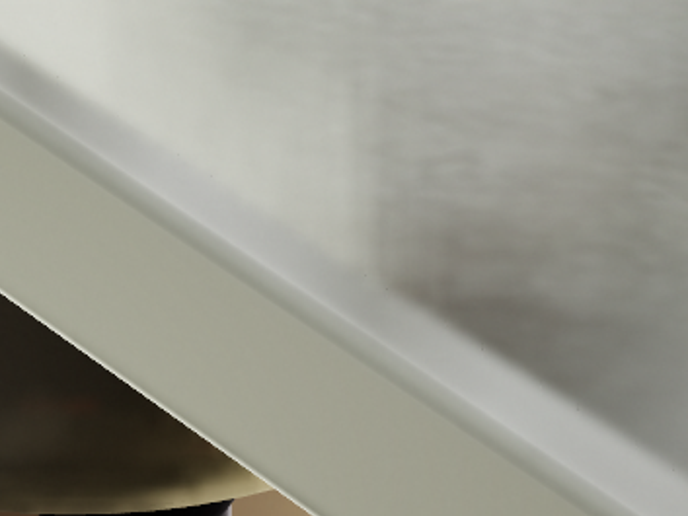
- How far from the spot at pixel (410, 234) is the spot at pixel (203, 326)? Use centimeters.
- 1.8 cm
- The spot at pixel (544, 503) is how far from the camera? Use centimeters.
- 42.1 cm
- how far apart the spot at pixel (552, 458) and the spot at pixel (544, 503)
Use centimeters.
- 0.3 cm
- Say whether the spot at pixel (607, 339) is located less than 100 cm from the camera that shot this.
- yes
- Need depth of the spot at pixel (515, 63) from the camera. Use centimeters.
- 48.3 cm
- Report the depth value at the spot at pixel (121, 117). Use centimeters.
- 47.2 cm
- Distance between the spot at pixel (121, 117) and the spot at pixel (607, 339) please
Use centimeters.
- 5.4 cm
